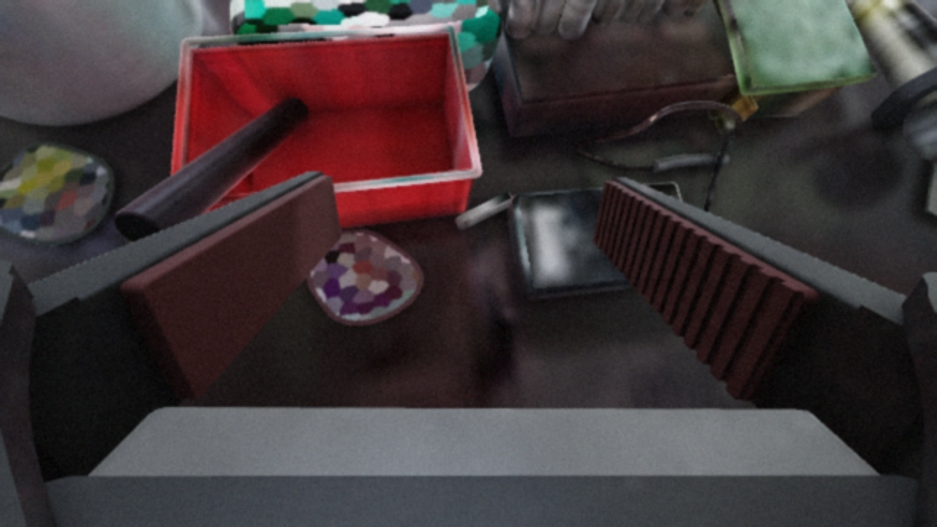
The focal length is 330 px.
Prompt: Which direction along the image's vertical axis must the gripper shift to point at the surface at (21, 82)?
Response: up

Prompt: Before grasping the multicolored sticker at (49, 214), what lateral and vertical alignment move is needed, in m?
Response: 0.242 m to the left / 0.027 m down

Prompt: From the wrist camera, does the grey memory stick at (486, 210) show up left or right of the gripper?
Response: right

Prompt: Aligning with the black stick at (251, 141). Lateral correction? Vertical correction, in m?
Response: 0.105 m to the left / 0.015 m up

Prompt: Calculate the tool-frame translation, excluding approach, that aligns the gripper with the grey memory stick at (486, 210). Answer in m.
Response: 0.013 m to the right / 0.028 m down

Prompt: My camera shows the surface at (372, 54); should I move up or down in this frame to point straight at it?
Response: up

